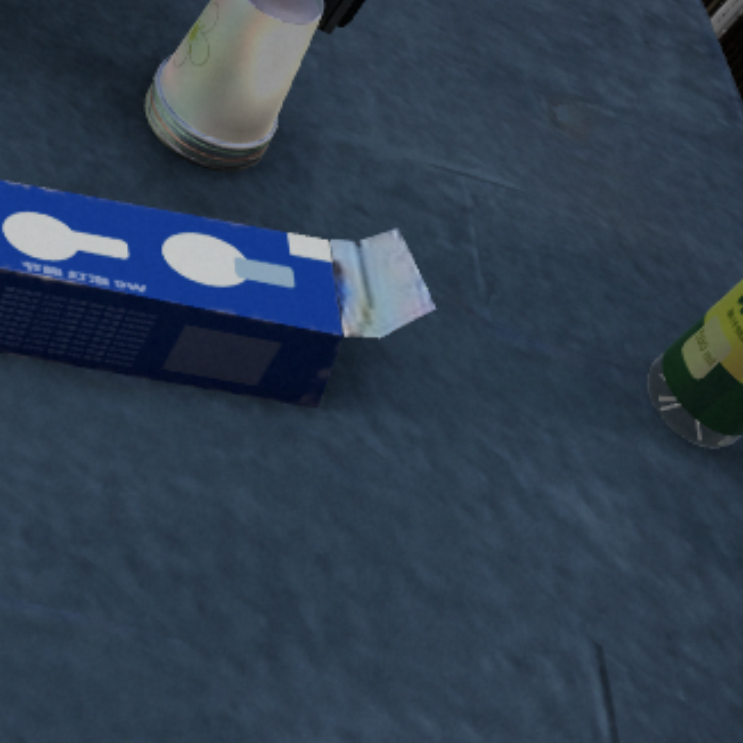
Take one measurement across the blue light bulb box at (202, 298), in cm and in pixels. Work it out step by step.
True span: about 8.2 cm
Endpoints: (191, 387), (212, 218)
Span in the image = sqrt((212 - 191)^2 + (387 - 218)^2) = 170 px
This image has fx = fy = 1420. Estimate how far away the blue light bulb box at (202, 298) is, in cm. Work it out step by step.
Distance from the camera = focal length * true span / span in the image = 1420 * 8.2 / 170 = 68.5 cm
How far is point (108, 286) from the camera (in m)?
0.63
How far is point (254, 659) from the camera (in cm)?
60.0
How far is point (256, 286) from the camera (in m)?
0.67
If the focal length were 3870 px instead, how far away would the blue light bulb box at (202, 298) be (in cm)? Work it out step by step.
Distance from the camera = focal length * true span / span in the image = 3870 * 8.2 / 170 = 186.7 cm
